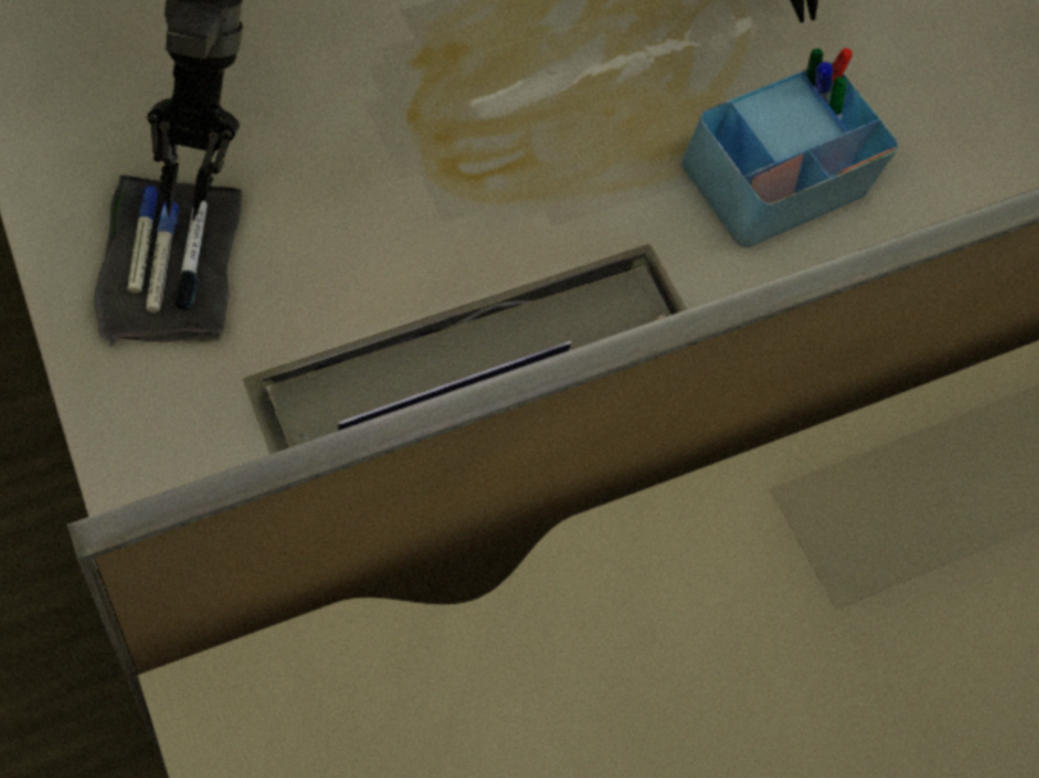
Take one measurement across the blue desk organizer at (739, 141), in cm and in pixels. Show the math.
Real span ≈ 22.5 cm
Edges: (698, 191), (876, 113)
Apparent span = √((876 − 698)² + (191 − 113)²) = 194 px
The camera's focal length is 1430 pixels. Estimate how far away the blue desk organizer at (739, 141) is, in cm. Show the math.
Distance from the camera = focal length × real span / apparent span = 1430 × 22.5 / 194 = 165.9 cm
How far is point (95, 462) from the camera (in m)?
1.491
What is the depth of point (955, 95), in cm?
182.8
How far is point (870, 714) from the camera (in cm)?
142.6
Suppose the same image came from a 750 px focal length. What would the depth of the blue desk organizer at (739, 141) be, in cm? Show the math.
Distance from the camera = focal length × real span / apparent span = 750 × 22.5 / 194 = 87.0 cm
